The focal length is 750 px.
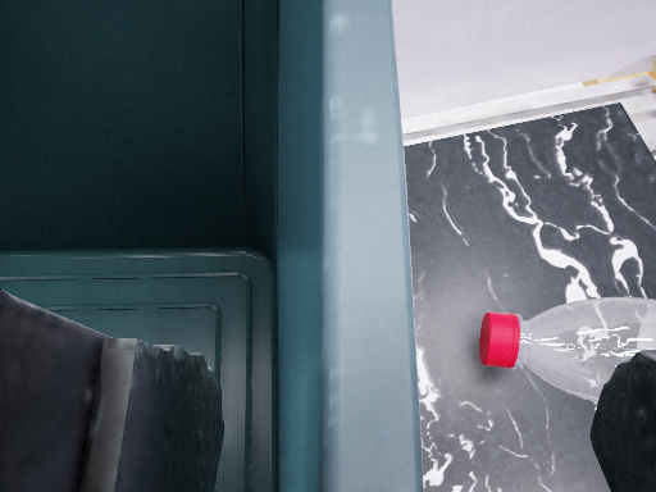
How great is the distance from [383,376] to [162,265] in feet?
1.37

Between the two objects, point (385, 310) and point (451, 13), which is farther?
point (451, 13)

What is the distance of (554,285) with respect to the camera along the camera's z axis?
49.0 centimetres

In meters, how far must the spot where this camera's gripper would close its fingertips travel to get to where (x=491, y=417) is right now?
0.37

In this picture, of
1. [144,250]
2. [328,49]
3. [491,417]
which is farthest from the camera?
[144,250]

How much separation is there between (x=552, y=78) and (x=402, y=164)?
0.54m

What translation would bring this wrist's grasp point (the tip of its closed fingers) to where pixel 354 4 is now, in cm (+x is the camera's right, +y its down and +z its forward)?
(-0.7, -4.9, 2.0)

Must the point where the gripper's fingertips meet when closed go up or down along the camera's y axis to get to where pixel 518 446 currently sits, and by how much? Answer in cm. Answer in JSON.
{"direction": "down", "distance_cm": 10.6}

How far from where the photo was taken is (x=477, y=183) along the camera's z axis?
529mm

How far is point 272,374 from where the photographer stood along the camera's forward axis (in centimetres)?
45.1

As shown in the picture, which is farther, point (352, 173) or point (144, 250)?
point (144, 250)

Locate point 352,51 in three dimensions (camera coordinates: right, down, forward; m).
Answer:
(0.004, -0.029, 0.110)

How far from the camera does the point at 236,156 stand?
41.1 centimetres

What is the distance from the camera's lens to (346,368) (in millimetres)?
85

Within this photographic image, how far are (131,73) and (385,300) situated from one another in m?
0.30

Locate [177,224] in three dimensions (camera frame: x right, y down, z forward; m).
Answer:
(-0.094, -0.013, 0.466)

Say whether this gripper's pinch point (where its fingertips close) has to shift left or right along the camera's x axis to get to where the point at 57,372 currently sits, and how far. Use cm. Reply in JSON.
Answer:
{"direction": "left", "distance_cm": 2.9}

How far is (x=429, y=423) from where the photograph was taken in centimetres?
44.1

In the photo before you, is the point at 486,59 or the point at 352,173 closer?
the point at 352,173

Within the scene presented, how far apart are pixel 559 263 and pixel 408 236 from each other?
42.9 cm

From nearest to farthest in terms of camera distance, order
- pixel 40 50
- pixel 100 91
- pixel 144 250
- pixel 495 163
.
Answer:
pixel 40 50 → pixel 100 91 → pixel 144 250 → pixel 495 163

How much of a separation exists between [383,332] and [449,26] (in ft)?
1.50

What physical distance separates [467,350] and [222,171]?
0.614 ft

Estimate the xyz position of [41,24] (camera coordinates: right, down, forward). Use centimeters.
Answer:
(-12.7, -9.8, 33.1)

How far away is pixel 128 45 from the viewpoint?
13.48 inches

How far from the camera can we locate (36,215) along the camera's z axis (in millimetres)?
452

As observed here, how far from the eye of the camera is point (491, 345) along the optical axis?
420 mm
